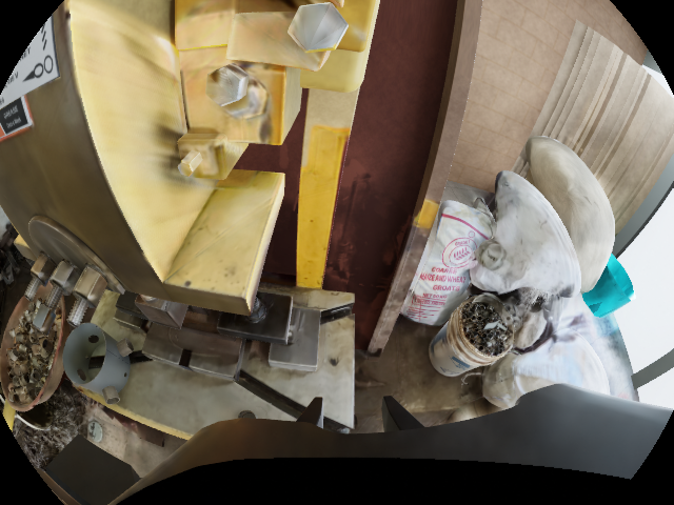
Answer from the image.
<question>Looking at this photo, what's the depth of the white bucket at column 457, row 359, in inches?</question>
<answer>36.1</answer>
<question>I'd like to know which is nearer the camera: the white printed sack at column 424, row 305 or the grey punched metal cylinder at column 115, row 365.</question>
<answer>grey punched metal cylinder</answer>
<question>Check which of the spot at column 156, row 152 and the spot at column 387, row 119 is farther from the camera.</question>
<answer>spot at column 387, row 119</answer>
<question>Along the camera's optical axis, how much farther is the spot at column 156, row 337 than the spot at column 255, row 223, in inches?</question>
<answer>6.1</answer>
<question>Need depth of the spot at column 158, row 143 from the camera. Measure in inches.</question>
<answer>3.8</answer>
<question>How far is the grey punched metal cylinder at column 115, row 365 away from the spot at column 158, row 143, in inches?</question>
<answer>14.4</answer>
<question>How far away does the spot at column 66, row 289 sit from the point where this was shot, in inches?</question>
<answer>4.0</answer>
<question>The spot at column 173, row 266: more than 3 in from the lens or not? True or false?</question>
<answer>True.</answer>
